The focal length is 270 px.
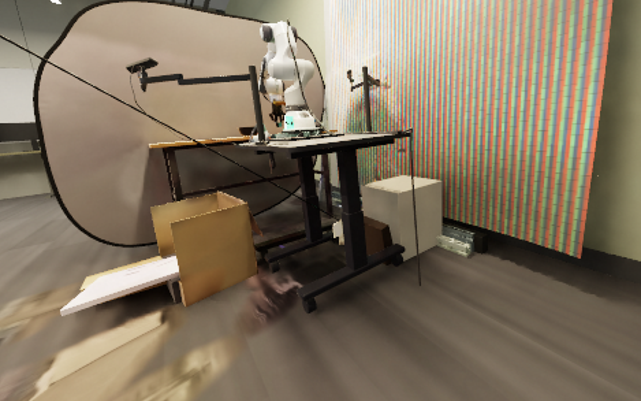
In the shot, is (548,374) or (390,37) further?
(390,37)

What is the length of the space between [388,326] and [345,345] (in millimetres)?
177

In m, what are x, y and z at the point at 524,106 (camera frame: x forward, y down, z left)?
(1.020, -0.422, -0.924)

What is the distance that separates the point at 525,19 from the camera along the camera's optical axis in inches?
37.14

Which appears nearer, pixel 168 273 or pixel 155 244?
pixel 168 273

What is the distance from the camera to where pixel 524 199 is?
1.097m

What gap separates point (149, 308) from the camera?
143.9 centimetres

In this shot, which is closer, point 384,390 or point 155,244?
point 384,390

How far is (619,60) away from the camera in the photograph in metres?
0.852

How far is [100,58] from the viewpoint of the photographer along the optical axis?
71.89 inches

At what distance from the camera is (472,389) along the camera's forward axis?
0.746 meters

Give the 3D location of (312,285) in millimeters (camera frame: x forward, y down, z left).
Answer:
(1191, 346, 9)

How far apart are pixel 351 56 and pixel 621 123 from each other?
1.802 m

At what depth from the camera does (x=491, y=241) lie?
1497 mm

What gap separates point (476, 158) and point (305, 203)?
96.4cm

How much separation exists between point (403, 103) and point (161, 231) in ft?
5.403

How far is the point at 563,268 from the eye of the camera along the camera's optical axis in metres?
1.138
